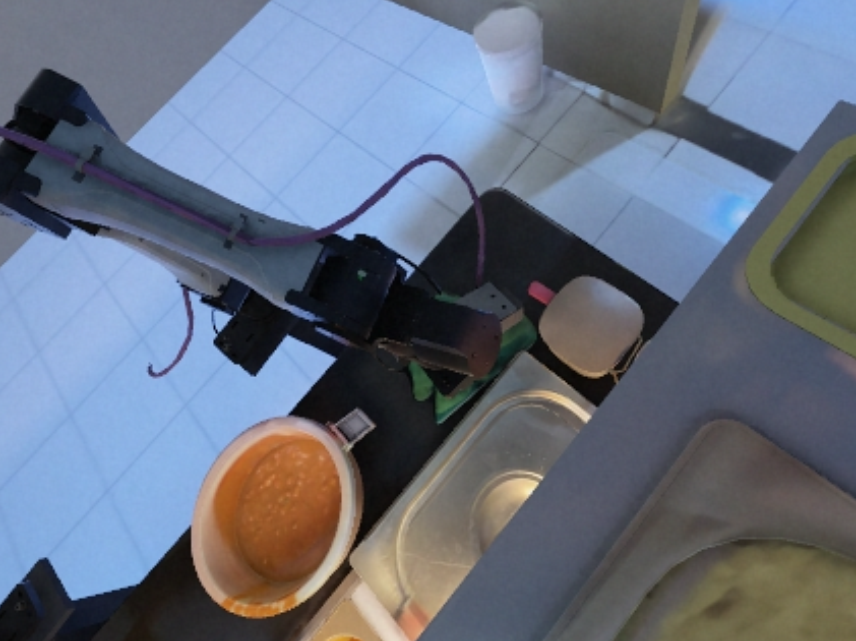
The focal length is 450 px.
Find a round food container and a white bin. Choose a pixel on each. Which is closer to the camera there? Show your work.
Round food container: pixel (291, 526), depth ≈ 58.4 cm
White bin: pixel (503, 41), depth ≈ 148.5 cm
Depths: 58.4 < 148.5
Closer: round food container
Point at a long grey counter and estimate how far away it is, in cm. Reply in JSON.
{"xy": [596, 491], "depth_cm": 16.4}
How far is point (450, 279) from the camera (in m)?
0.676
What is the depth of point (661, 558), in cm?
14.8
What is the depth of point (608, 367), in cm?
51.3
